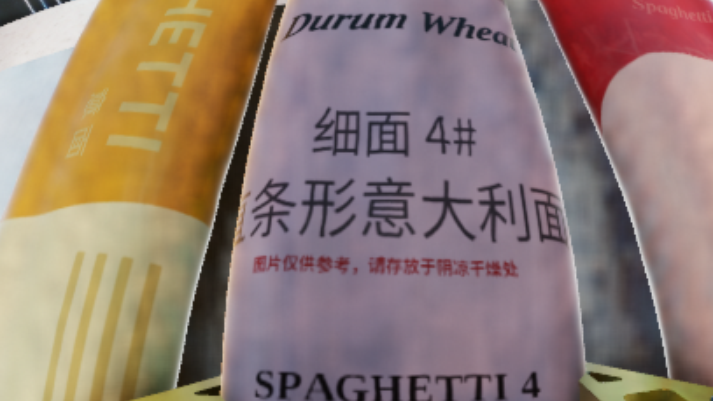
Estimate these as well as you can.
[request] Q: in the gripper's own frame, how should the end effector translate to align with the yellow pasta bag at (184, 88)?
[reply] Just 2.3 in left and 2.3 in up.
[request] How far forward, along the gripper's axis, is the yellow pasta bag at (184, 88) from the tips of the jaws?
[reply] About 1.7 in along the axis.
